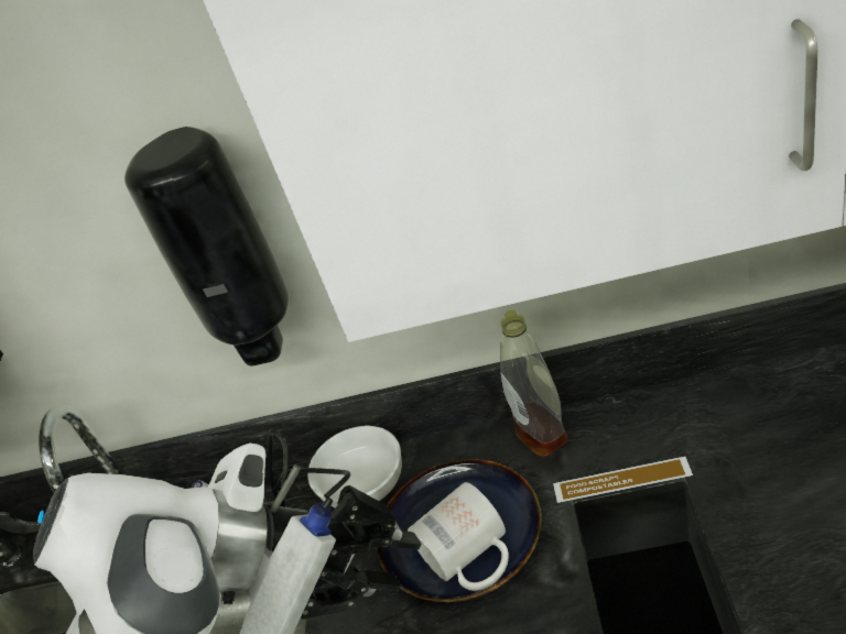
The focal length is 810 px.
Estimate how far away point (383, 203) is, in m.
0.619
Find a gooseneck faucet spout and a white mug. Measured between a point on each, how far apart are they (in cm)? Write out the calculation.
Gooseneck faucet spout: pixel (46, 427), depth ≈ 99.4 cm
White mug: pixel (443, 533), depth ≈ 98.2 cm
Gap across the image ≈ 50.2 cm
Depth gap = 99.4 − 98.2 = 1.2 cm
Straight-line distance = √(gap across the image² + depth gap²) = √(50.2² + 1.2²) = 50.2 cm
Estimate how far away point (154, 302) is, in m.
1.067
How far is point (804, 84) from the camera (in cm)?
57.4
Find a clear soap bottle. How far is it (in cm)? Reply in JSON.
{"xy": [533, 375], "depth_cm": 104.5}
